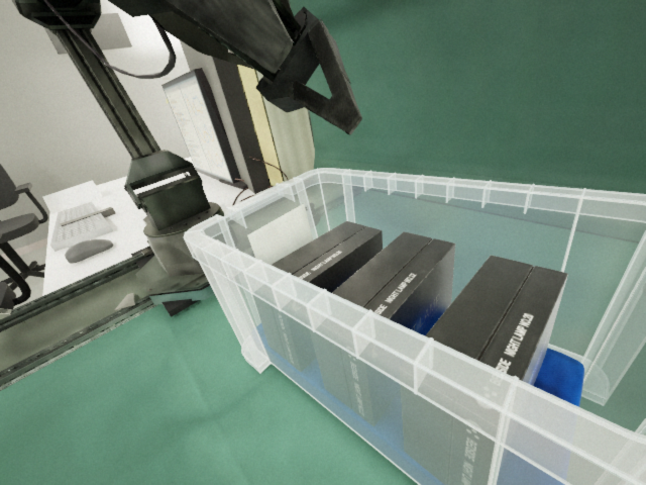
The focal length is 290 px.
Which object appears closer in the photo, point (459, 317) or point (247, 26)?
point (247, 26)

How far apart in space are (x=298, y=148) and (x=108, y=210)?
661 mm

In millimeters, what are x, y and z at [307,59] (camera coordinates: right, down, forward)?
(-11, -130, 203)

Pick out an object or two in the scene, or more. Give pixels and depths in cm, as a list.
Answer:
- mouse [84,252]: 67.4 cm
- dark grey box [394,258]: 25.2 cm
- keyboard [68,239]: 77.2 cm
- desk screen [204,78]: 83.8 cm

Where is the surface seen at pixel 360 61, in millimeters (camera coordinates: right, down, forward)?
(74, -352, 556)

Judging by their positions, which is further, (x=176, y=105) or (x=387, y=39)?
(x=176, y=105)

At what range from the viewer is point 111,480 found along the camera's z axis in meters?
0.24

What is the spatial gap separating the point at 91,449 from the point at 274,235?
26.6 centimetres

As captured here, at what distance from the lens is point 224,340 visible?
14.22 inches

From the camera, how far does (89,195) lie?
3.859ft

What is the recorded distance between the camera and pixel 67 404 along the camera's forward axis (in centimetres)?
31.9

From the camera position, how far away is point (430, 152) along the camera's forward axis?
0.53m

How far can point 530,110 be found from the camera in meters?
0.40

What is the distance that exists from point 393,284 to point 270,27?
0.18m

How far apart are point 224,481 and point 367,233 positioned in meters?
0.25

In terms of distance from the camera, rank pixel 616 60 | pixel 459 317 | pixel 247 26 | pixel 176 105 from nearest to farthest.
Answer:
pixel 247 26 → pixel 459 317 → pixel 616 60 → pixel 176 105

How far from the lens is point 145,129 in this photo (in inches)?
17.49

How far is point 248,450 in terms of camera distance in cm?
24.6
